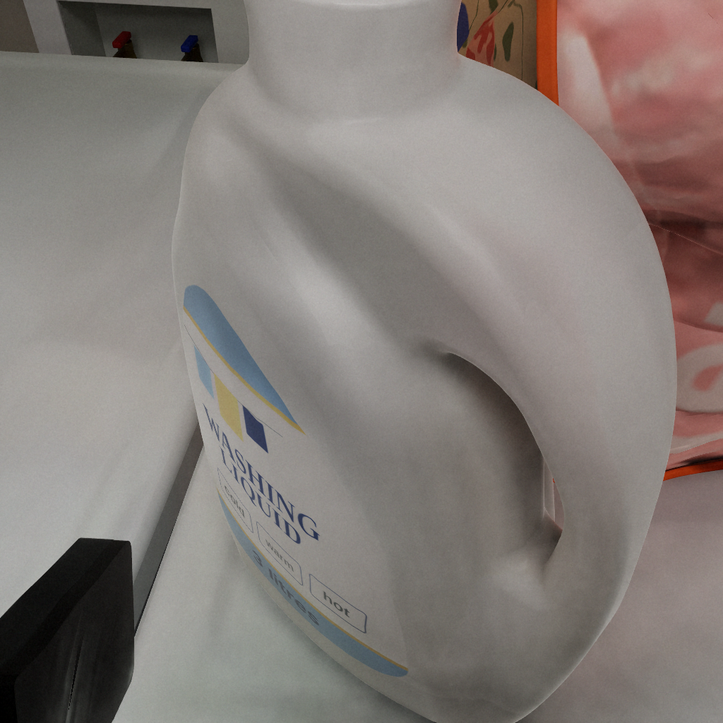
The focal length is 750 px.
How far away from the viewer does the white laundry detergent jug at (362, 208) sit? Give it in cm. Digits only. 17.6
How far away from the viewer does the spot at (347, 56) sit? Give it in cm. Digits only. 16.9
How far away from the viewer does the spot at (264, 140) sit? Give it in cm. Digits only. 19.2
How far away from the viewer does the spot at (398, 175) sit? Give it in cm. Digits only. 16.9
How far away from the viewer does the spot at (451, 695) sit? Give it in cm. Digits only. 28.8
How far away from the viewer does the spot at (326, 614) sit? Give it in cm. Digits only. 29.6
